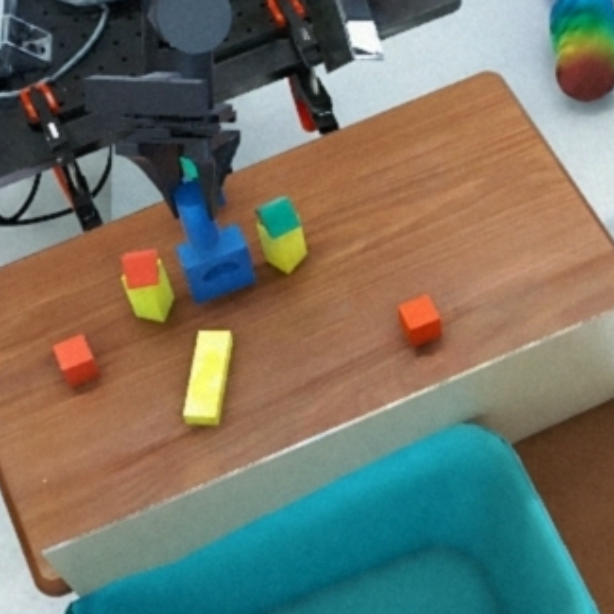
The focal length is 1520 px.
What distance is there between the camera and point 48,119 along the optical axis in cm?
150.1

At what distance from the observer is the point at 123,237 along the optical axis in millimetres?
1487

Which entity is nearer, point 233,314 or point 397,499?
point 397,499

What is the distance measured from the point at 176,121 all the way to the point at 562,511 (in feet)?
1.687

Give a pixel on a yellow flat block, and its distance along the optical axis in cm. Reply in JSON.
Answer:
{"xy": [204, 393], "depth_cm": 135.7}

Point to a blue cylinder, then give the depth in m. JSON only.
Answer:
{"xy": [204, 238], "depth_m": 1.355}

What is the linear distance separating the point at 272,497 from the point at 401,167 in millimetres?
401

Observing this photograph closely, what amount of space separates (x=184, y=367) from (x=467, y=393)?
298mm

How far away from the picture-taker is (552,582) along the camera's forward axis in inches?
48.09

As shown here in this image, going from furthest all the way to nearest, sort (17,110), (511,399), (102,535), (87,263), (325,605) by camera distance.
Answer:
(17,110) > (87,263) > (325,605) > (511,399) > (102,535)

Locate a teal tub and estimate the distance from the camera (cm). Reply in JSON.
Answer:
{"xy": [348, 609], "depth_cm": 137.9}

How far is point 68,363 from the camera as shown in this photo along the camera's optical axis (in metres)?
1.375

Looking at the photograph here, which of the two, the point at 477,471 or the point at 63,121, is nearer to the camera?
the point at 477,471

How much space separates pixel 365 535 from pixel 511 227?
0.323m

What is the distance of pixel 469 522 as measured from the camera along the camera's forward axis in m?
1.360

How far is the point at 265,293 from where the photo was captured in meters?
1.428

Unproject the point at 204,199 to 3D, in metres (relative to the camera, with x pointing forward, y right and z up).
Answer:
(1.313, -0.086, 0.091)

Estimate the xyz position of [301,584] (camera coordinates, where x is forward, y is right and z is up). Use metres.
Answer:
(1.380, -0.006, -0.253)

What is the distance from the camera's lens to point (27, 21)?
1625 mm

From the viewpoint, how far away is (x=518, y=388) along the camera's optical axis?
1.267m
